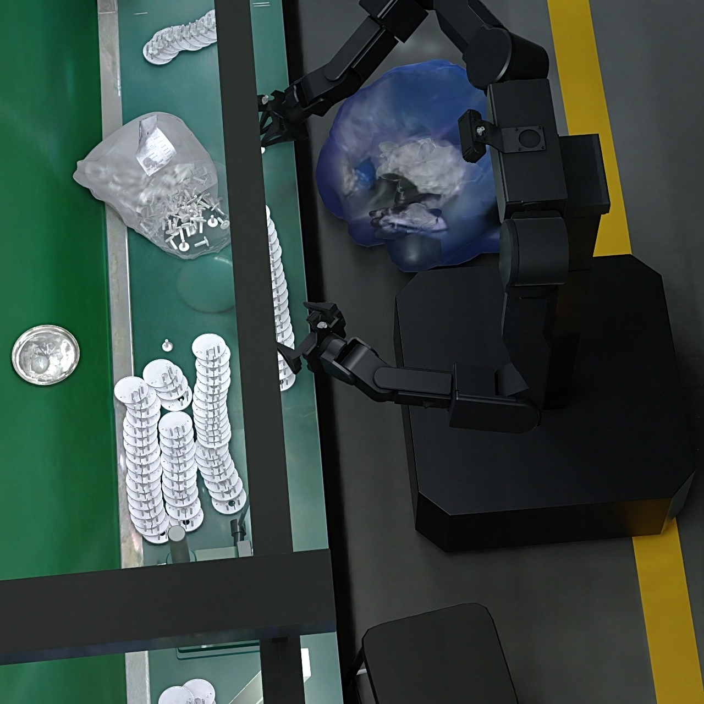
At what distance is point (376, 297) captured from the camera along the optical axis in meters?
5.347

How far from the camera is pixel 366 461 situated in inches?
202.80

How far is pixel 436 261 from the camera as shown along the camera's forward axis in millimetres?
5242

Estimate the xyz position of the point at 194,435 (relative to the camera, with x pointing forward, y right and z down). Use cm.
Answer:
(435.6, -30.3, 16.2)

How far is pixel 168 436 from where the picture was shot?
14.244 ft

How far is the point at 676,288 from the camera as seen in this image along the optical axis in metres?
5.362

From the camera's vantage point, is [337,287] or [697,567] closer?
[697,567]

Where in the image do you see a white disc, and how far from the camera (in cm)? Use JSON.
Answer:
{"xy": [157, 369], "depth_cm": 441.4}

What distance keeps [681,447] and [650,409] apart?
11.0cm

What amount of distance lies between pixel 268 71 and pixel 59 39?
45.4 centimetres

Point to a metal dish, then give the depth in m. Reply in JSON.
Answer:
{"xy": [47, 348], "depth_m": 4.443}

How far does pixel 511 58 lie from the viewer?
13.633 ft

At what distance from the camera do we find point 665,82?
563.2cm

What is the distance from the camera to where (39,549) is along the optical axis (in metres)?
4.250

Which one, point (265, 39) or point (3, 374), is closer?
point (3, 374)

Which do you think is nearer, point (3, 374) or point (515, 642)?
point (3, 374)

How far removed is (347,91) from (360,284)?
927 millimetres

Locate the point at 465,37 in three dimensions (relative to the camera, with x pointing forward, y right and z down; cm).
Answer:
(428.2, 21.5, -59.8)

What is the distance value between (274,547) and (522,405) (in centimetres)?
150.4
